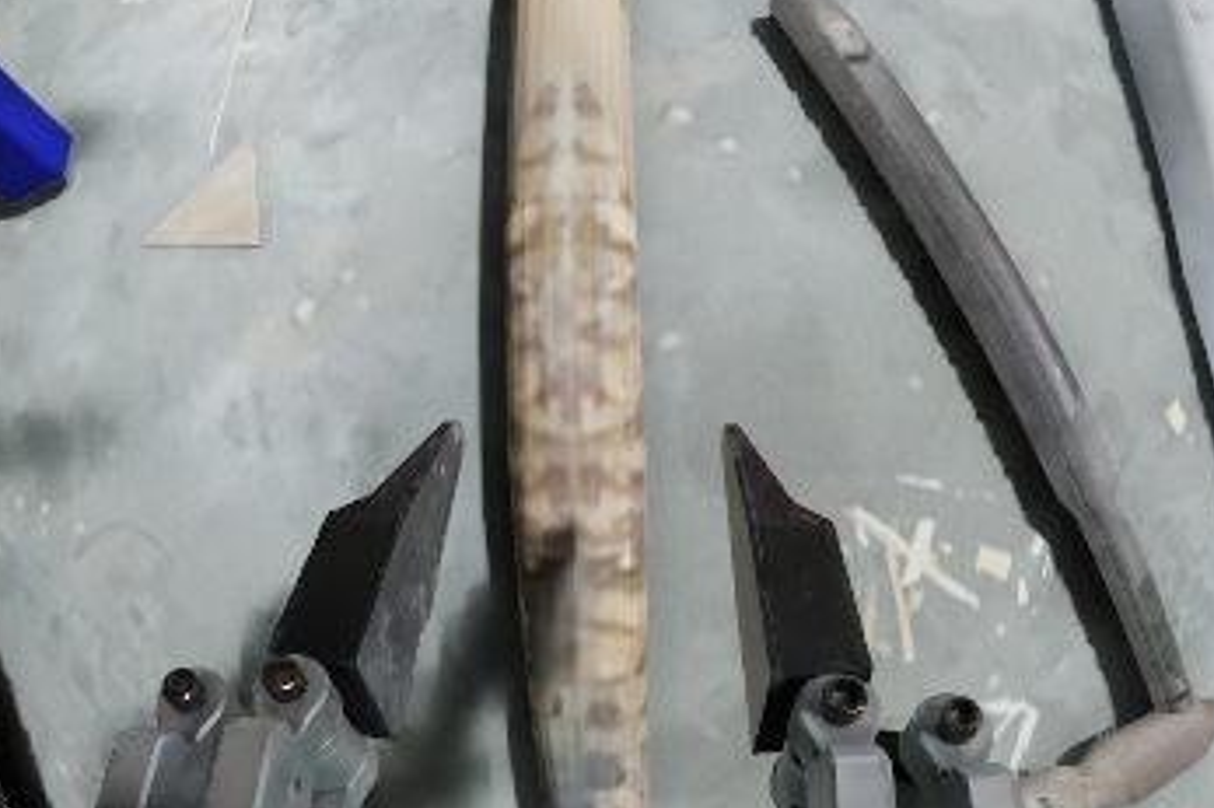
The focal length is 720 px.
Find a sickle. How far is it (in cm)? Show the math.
Pixel: (551, 295)
Opposite edges: (507, 369), (639, 364)
Span in the image = √((639 − 507)² + (369 − 364)²) = 132 px
Physical span ≈ 3.7 cm
Distance = focal length × physical span / span in the image = 720 × 3.7 / 132 = 20.2 cm
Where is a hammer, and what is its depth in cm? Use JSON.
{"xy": [893, 145], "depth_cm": 22.3}
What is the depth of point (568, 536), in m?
0.183
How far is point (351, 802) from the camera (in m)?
0.071
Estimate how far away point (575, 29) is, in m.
0.216
